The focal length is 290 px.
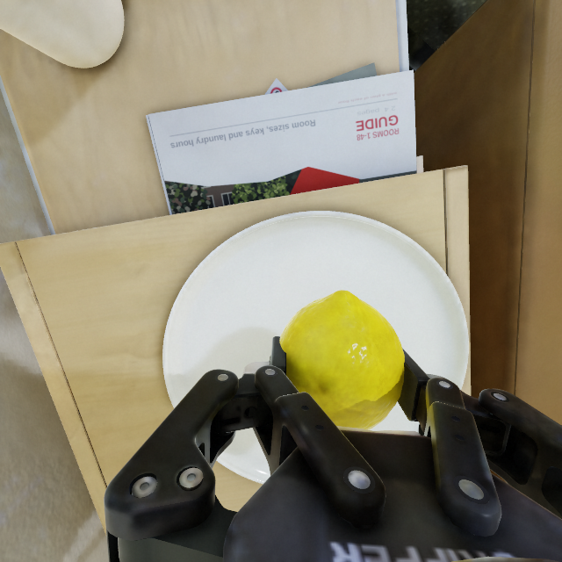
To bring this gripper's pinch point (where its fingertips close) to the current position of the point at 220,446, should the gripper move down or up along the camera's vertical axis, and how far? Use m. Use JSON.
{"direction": "down", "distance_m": 0.020}

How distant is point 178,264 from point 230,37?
19.4cm

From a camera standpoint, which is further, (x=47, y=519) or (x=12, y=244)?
(x=47, y=519)

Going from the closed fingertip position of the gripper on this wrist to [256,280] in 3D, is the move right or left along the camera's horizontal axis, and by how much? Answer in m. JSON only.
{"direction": "left", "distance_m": 0.051}

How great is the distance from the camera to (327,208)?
0.236m

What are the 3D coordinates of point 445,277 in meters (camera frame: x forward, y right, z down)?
(0.234, 0.134, -0.002)

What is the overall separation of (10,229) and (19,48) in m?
0.221

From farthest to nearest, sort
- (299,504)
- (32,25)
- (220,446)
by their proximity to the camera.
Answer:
1. (32,25)
2. (220,446)
3. (299,504)

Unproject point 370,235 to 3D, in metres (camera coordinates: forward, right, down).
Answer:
(0.235, 0.073, -0.037)

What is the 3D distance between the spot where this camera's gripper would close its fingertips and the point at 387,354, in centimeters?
4.3

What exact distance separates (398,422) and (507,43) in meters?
0.368

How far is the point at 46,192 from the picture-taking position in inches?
10.45

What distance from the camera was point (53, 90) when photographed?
0.806ft

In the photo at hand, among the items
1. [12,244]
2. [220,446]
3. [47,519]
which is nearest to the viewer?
[220,446]

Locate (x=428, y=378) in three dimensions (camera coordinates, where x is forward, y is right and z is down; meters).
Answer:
(0.126, 0.064, 0.043)

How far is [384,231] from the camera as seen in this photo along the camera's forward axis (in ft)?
0.752

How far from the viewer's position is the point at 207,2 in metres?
0.232

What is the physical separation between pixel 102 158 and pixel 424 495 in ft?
1.041

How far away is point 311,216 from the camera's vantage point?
22.3 cm

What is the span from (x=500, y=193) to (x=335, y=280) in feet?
0.691

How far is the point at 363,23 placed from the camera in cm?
23.7

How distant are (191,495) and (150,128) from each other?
27.4 cm

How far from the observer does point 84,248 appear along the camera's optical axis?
24.1cm

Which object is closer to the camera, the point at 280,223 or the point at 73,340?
the point at 280,223

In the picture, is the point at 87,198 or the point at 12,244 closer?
the point at 12,244

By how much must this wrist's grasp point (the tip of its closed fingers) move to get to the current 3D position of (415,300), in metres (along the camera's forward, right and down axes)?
(0.081, 0.086, -0.025)

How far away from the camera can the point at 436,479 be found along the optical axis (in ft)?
0.235
